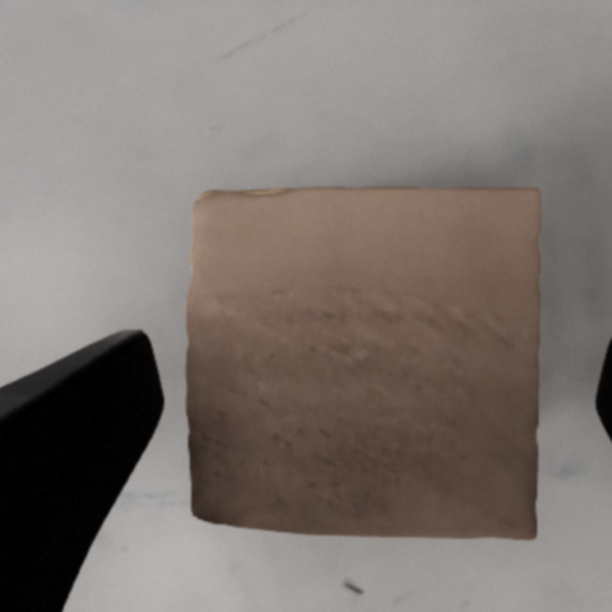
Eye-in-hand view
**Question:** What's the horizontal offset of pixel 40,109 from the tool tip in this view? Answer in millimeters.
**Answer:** The horizontal offset in the image from the tool tip to pixel 40,109 is 97mm to the left.

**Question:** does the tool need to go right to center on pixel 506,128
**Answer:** Yes

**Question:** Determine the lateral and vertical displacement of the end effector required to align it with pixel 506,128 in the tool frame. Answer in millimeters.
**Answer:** To line the gripper up with pixel 506,128 in its own frame, it should move 36mm to the right and 46mm up.

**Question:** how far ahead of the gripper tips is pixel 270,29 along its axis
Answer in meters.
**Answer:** Along where the gripper points, the separation between its tips and pixel 270,29 is 0.065m.

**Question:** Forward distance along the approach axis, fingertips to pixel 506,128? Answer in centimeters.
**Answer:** The remaining forward travel before the fingers are even with pixel 506,128 is 5.2cm.

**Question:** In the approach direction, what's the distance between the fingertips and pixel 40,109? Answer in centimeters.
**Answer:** The along-axis distance from the fingertips to pixel 40,109 works out to 5.8cm.

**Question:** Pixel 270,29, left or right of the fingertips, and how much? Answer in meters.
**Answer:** The lateral offset of pixel 270,29 from the gripper fingertips is 0.030m to the left.

